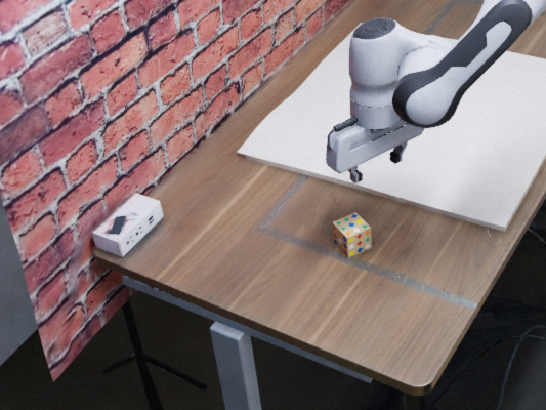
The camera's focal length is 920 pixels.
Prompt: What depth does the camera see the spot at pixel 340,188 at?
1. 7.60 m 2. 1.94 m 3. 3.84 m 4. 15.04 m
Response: 2

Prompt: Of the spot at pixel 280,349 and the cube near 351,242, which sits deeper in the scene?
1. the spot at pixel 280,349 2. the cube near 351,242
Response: 1

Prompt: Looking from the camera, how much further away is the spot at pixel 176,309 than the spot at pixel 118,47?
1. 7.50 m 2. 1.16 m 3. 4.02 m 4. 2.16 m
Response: 2

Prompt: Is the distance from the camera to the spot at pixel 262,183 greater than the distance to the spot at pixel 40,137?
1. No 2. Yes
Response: 2

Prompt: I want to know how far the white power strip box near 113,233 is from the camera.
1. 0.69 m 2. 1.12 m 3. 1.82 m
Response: 3

